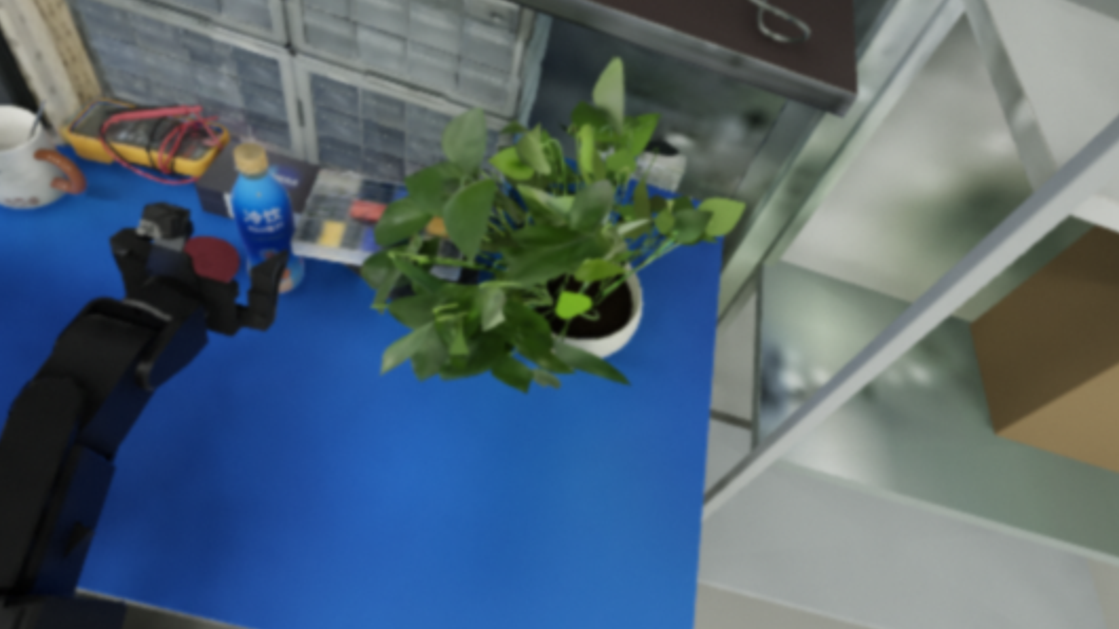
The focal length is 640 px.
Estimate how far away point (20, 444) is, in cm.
46.0
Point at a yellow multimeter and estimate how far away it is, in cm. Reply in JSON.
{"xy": [191, 150], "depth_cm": 84.1}
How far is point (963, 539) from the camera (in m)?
1.605
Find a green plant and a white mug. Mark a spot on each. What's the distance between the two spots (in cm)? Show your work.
Green plant: pixel (571, 313), depth ≈ 63.4 cm
White mug: pixel (11, 167), depth ≈ 72.4 cm
Gap in the image plane ≈ 66.1 cm
Depth gap = 72.4 - 63.4 = 9.0 cm
Distance = √(gap in the image plane² + depth gap²) = √(66.1² + 9.0²) = 66.7 cm
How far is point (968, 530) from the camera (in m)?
1.623
